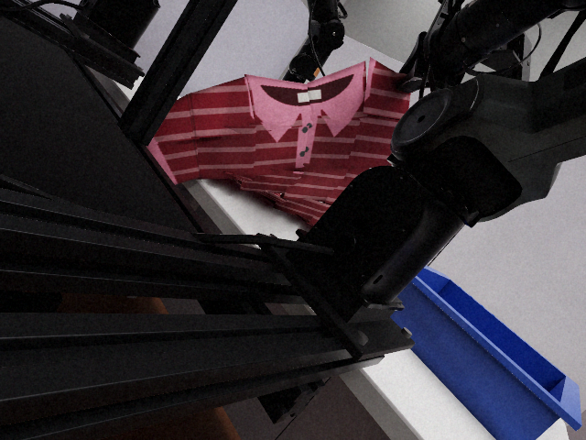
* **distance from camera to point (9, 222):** 5.6 inches.
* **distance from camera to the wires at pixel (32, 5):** 20.3 inches.
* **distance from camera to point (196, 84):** 44.8 inches.
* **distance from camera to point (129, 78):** 25.4 inches.
